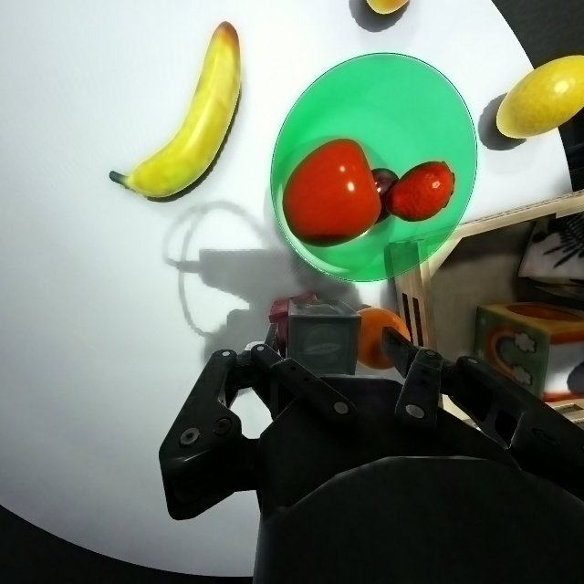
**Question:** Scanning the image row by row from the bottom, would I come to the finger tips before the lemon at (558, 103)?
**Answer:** Yes.

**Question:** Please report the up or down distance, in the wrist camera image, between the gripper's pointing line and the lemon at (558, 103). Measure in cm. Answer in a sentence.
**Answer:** That's 18.8cm up, gripper frame.

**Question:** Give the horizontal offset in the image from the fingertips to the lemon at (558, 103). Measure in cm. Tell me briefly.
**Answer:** Probably 19.2cm to the right.

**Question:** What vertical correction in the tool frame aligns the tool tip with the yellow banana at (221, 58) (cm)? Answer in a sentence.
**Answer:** Shift 22.8cm up to line up.

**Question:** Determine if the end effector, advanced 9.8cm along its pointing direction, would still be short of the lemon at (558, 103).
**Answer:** no

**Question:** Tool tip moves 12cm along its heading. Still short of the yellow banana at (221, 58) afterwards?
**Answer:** no

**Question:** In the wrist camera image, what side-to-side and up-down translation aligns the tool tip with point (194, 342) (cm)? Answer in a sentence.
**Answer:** Move the gripper 17.0cm to the left and 6.1cm down.

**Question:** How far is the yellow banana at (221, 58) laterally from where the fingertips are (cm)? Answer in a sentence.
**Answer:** That's 9.4cm to the left.

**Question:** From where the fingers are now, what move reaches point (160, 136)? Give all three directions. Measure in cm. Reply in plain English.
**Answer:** To get to point (160, 136): 17.8cm to the left, 18.7cm up and 8.2cm forward.

